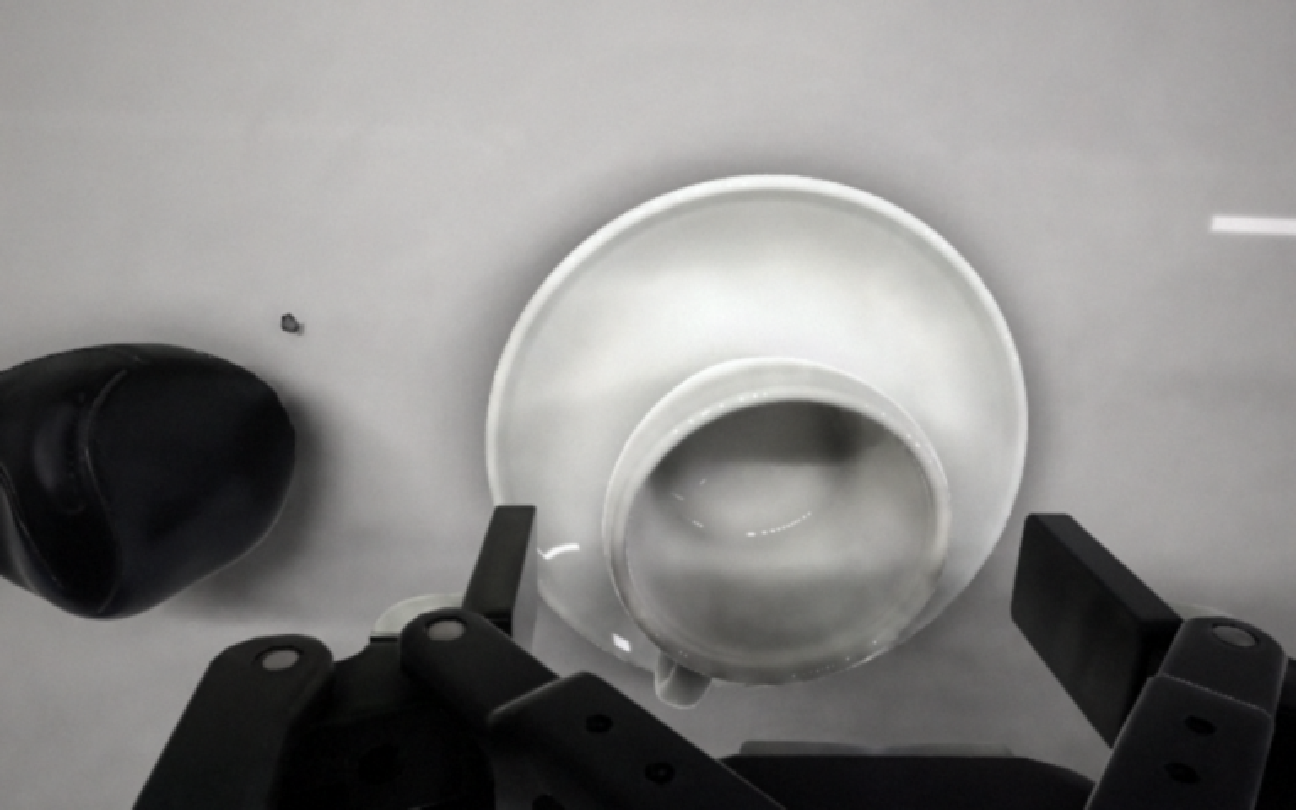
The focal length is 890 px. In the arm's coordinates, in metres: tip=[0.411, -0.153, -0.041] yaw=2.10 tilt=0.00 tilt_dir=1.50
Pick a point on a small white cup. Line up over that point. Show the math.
Small white cup: at (792, 496)
Going straight down, the gripper lands at: (742, 453)
Error right in the picture: about 0.013 m
Error up in the picture: about -0.010 m
Picture right, in the arm's axes = (cos(yaw), sin(yaw)) = (cos(2.10), sin(2.10)) = (-0.505, 0.863)
Picture up, in the arm's axes = (-sin(yaw), cos(yaw)) = (-0.863, -0.505)
Move = error right * picture right + error up * picture up = 0.013 * (-0.505, 0.863) + (-0.010) * (-0.863, -0.505) = (0.002, 0.016) m
Target = tip + move = (0.411, -0.153) + (0.002, 0.016) = (0.413, -0.137) m
Length of the move = sqrt(0.002^2 + 0.016^2) = 0.016 m
Lined up before moving (within 0.02 m)? 0.016 < 0.02, so yes
